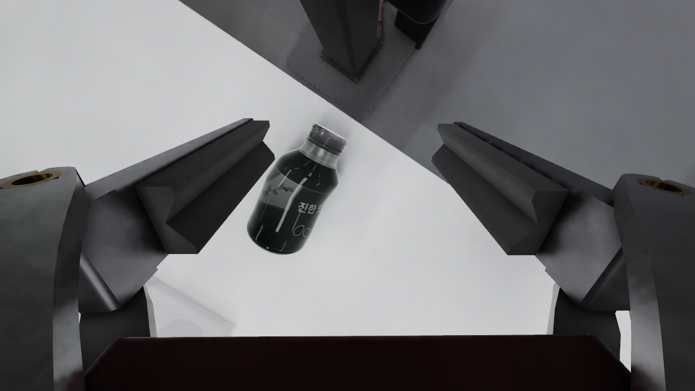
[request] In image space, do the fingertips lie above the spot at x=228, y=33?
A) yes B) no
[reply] B
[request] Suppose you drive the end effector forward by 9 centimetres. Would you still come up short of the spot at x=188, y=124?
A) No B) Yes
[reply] B
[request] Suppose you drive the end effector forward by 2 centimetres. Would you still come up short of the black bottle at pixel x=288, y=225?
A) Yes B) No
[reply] A
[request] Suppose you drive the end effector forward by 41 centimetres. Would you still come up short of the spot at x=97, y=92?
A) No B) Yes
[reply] A
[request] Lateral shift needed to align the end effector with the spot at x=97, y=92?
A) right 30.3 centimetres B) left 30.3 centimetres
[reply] B
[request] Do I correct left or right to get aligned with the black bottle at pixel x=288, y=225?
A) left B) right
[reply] A
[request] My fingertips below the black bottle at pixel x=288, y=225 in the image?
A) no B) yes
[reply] A
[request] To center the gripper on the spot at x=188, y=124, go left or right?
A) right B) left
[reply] B
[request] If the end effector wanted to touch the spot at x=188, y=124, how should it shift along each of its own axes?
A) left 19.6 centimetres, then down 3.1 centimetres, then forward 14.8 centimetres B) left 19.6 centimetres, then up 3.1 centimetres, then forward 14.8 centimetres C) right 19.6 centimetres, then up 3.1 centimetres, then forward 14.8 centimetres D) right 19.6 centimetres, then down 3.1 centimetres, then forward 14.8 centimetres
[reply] A
